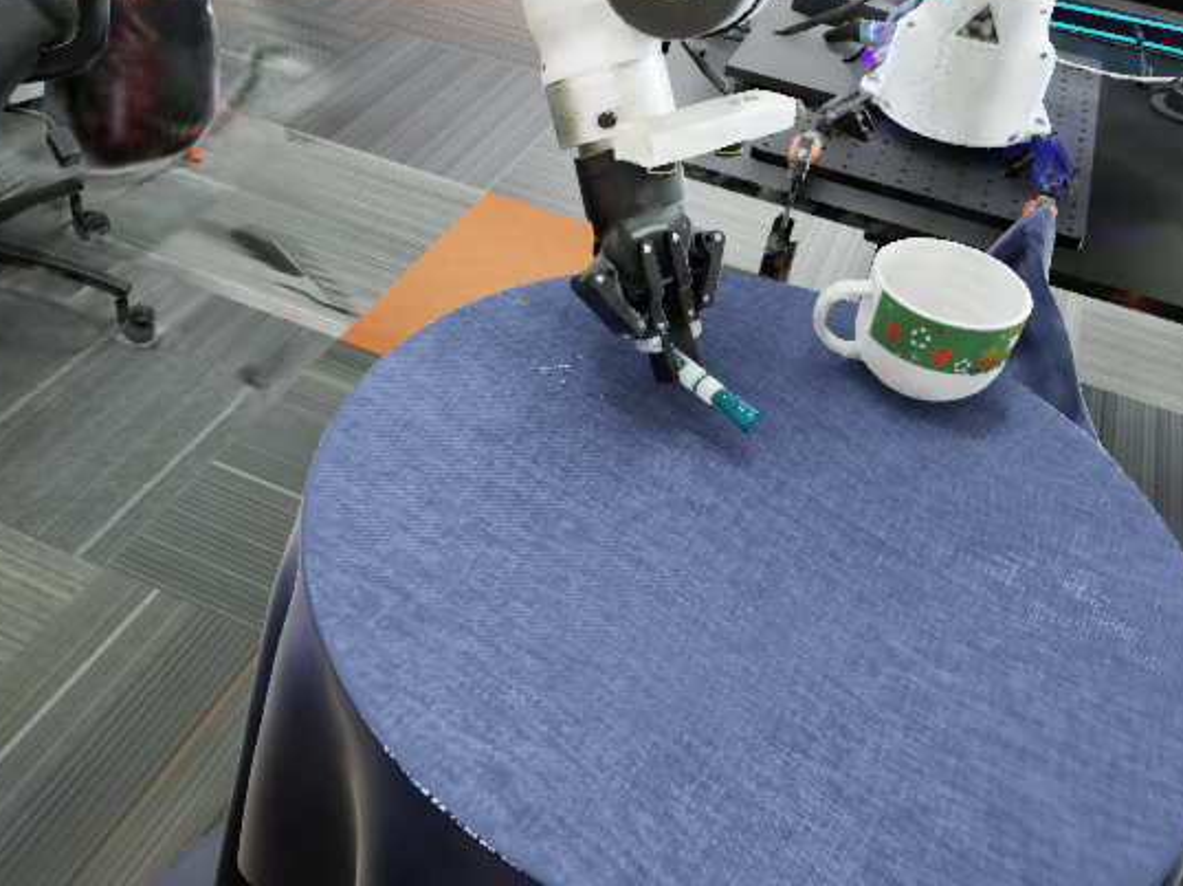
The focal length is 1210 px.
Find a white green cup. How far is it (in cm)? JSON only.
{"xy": [944, 306], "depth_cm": 99.0}
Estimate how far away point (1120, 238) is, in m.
1.092
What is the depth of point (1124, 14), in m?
1.464
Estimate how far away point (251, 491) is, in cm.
181.2
